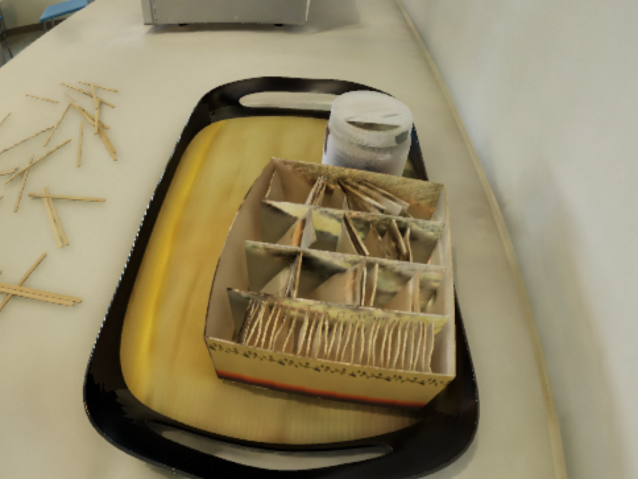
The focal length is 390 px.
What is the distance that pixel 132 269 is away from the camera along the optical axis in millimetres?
309

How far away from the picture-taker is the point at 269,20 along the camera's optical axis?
2.210 ft

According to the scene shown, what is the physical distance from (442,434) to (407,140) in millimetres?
247

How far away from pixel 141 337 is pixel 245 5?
0.638m

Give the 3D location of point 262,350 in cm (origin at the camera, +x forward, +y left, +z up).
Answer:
(21.0, 3.1, -6.1)

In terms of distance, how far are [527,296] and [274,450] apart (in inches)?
10.28

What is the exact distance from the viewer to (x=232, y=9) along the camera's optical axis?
65.5 centimetres

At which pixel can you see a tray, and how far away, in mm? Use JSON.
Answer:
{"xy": [145, 309], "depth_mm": 297}

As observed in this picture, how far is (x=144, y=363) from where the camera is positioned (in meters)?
0.267

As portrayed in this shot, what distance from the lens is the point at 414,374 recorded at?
20.8 cm

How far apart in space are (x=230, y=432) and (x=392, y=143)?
0.259 meters

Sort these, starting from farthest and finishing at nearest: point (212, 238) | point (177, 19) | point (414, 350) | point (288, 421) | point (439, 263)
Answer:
point (177, 19)
point (212, 238)
point (439, 263)
point (288, 421)
point (414, 350)

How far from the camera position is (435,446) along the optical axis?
0.720 ft

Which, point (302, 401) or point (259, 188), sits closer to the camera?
point (302, 401)

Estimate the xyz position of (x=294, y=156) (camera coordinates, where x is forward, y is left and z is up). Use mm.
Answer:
(434, 27, 93)

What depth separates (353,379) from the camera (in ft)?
0.734

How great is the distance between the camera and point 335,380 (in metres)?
0.229
